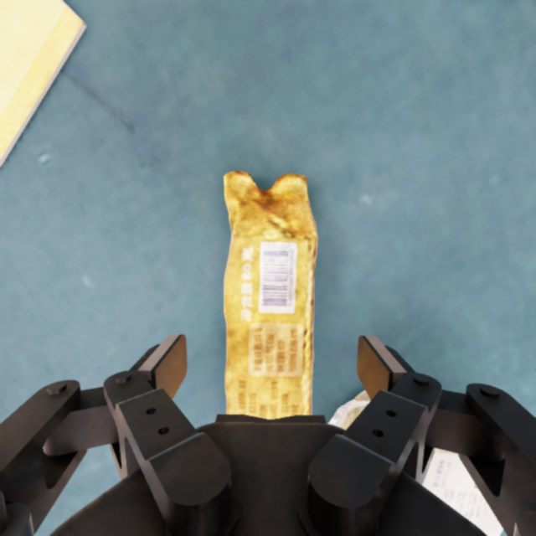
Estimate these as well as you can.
[request] Test item: indicate whether the gold wrapped snack packet at pixel [252, 291] is located left or right of the gripper.
[a] left
[b] right
[reply] [a] left
[request] Which of pixel [252, 403] or pixel [6, 38] is nearest the gripper's fingertips?
[a] pixel [6, 38]
[b] pixel [252, 403]
[reply] [b] pixel [252, 403]
[request] How much more forward travel do the fingers need to be level with the gold wrapped snack packet at pixel [252, 291]?
[a] 0.02 m
[b] 0.01 m
[reply] [b] 0.01 m
[request] My fingers need to get to pixel [268, 220]. Left or right, up or down, forward or back, by how much each?
[a] 0.00 m left, then 0.06 m down, then 0.02 m forward
[b] 0.00 m left, then 0.06 m up, then 0.02 m forward
[reply] [b] 0.00 m left, then 0.06 m up, then 0.02 m forward
